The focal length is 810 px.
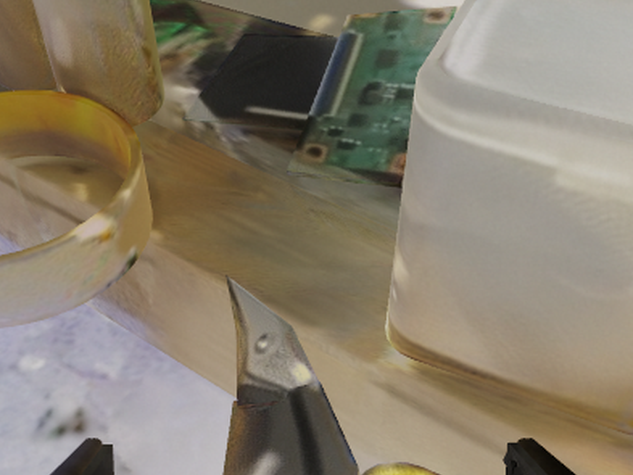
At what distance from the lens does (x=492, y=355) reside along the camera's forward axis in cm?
20.3

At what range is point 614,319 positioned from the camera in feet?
0.591

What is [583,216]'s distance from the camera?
0.167 meters

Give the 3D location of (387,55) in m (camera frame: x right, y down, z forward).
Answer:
(0.024, -0.061, 0.285)

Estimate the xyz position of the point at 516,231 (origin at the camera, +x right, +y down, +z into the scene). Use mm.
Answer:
(43, -1, 176)

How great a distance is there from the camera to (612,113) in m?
0.160

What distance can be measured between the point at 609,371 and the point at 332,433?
67mm

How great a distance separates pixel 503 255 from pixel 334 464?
0.197 ft

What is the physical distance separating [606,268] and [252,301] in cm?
9.0

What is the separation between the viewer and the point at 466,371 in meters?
0.211

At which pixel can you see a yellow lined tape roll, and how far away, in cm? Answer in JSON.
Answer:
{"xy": [37, 282], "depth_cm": 21.5}

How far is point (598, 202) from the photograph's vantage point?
16.3 cm

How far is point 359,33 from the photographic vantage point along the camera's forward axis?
29.1cm

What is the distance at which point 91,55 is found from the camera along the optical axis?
259mm
